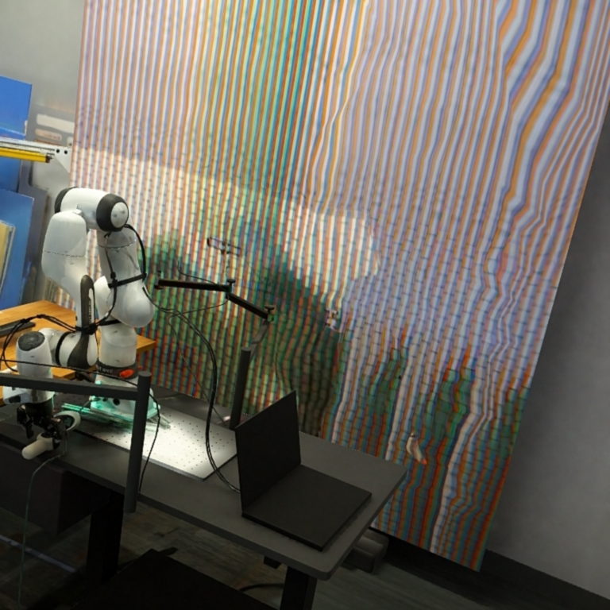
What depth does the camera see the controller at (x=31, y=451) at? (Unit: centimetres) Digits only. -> 218
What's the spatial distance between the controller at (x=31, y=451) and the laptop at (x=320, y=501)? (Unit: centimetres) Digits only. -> 80
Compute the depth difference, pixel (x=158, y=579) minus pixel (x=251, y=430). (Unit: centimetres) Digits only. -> 56
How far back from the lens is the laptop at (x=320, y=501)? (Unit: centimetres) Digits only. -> 220
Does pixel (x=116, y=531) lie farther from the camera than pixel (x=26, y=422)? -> yes
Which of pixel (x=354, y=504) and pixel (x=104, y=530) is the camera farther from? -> pixel (x=104, y=530)
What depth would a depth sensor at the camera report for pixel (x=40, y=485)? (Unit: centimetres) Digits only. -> 225
